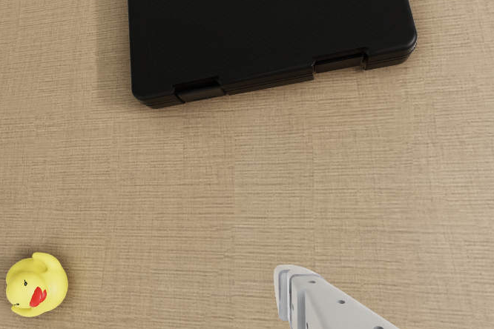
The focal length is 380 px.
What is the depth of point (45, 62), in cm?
25.8
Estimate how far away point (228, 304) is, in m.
0.19
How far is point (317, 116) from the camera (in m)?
0.20
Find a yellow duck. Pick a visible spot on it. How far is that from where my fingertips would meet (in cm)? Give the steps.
Where the fingertips would meet: at (223, 278), depth ≈ 9.9 cm
Yellow duck: at (34, 293), depth ≈ 19.6 cm
Forward = object depth - fingertip depth = 19.6 - 9.9 = 9.7 cm
Right of the fingertips ≈ -9.8 cm
Down from the fingertips ≈ 4.7 cm
Total distance = √(forward² + right² + down²) = √(9.7² + (-9.8)² + 4.7²) = 14.6 cm
